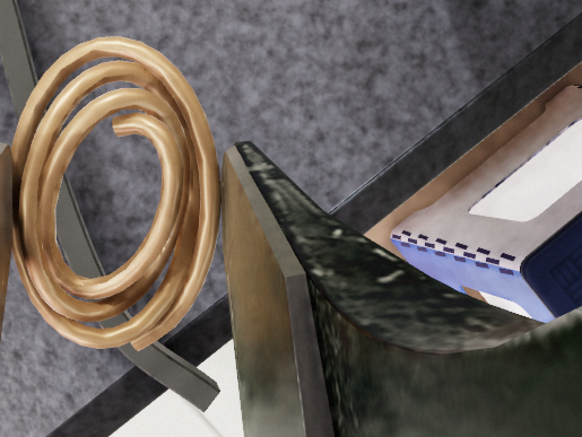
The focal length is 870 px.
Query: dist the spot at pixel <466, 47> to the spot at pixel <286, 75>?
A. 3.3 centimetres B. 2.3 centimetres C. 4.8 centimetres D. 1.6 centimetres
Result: C
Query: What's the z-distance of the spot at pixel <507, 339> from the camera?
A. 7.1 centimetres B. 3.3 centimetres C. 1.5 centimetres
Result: A
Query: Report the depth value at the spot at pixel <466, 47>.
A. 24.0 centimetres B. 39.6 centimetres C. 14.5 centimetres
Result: A
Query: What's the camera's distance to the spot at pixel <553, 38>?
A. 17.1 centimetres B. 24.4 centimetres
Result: B
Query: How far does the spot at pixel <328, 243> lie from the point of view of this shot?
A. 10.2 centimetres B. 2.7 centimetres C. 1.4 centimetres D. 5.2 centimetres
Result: A
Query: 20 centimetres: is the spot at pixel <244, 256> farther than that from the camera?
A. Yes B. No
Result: B
